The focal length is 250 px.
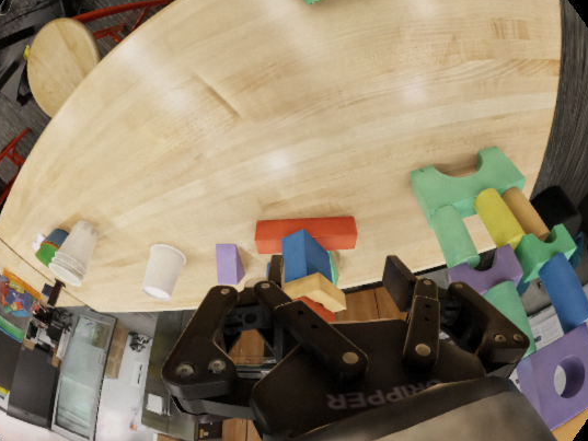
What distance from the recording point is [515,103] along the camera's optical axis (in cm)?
21.5

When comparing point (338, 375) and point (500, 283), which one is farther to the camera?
point (500, 283)

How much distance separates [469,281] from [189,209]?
0.380m

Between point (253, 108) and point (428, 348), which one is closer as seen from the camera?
point (428, 348)

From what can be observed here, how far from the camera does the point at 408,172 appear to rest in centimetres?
31.3

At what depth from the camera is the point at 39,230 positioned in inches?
15.76

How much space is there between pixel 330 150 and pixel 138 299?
28.33 inches

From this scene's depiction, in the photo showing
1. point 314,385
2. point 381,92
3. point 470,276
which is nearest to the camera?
point 314,385

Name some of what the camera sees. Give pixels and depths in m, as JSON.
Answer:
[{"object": "pale yellow block", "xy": [299, 288], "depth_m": 0.280}, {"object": "yellow cylinder block", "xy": [500, 233], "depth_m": 0.198}, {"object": "red long block", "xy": [318, 229], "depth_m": 0.361}, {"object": "blue cylinder block", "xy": [558, 282], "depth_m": 0.132}, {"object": "stool", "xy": [71, 51], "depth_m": 0.346}, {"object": "purple block", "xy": [528, 363], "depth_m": 0.114}]

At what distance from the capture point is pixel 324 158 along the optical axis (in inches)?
11.81

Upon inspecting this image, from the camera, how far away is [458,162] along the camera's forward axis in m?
0.296

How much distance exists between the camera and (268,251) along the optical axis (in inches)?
14.78

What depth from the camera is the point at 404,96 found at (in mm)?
235

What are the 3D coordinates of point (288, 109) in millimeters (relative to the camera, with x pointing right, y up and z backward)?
(-5, 121, -253)

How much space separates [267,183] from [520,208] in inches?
12.96

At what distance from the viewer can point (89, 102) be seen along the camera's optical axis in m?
0.214

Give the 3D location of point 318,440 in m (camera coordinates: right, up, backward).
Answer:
(0.005, -0.040, -0.033)

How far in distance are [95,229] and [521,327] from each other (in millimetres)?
657
